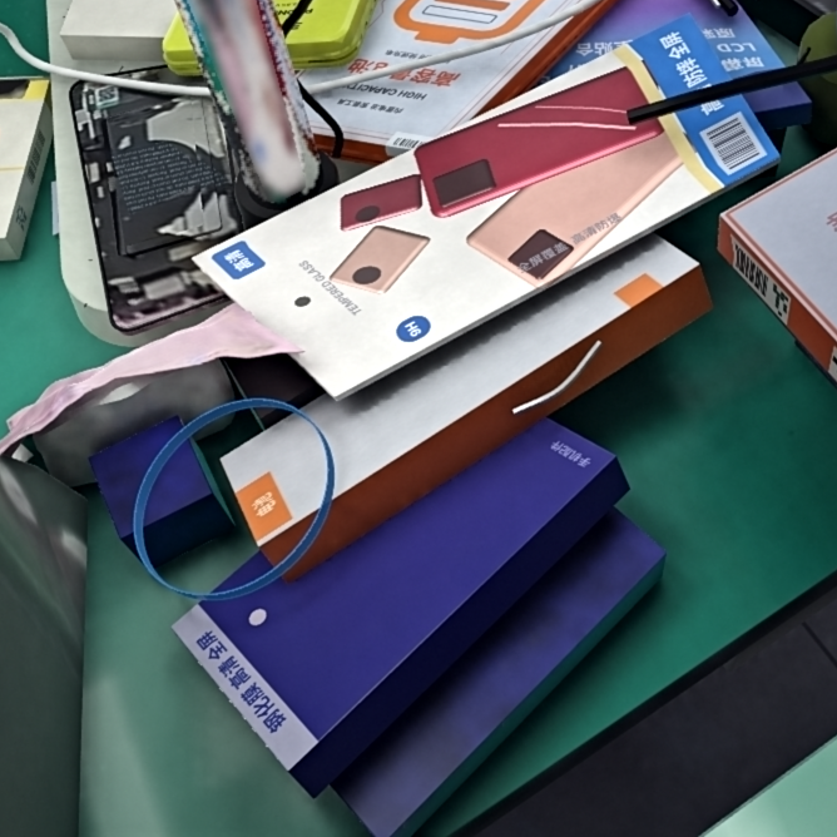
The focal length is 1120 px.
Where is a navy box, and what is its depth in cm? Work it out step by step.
Position in the image: (308, 709)
Edges: (241, 714), (554, 421)
Size in pixels = sqrt((554 - 241)^2 + (714 - 421)^2) = 429 px
Real size: about 14.5 cm
Distance = focal length * real size / size in pixels = 1120 * 14.5 / 429 = 37.9 cm
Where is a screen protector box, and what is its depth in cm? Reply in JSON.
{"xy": [535, 203], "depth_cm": 43.5}
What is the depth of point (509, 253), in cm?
42.5
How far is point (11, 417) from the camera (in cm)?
46.4
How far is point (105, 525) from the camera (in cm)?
44.0
